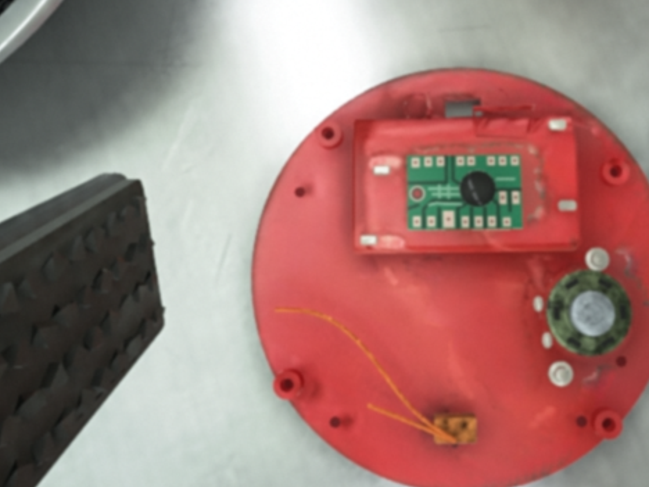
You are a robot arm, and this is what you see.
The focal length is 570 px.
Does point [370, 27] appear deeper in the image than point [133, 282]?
yes
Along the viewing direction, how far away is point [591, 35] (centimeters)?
16.7cm
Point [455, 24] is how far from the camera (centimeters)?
17.6cm
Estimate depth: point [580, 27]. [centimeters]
16.8cm
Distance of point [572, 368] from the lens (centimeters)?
16.2cm
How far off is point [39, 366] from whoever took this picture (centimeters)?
7.0cm
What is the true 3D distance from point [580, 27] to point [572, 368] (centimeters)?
10.7cm
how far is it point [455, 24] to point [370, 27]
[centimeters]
2.7cm
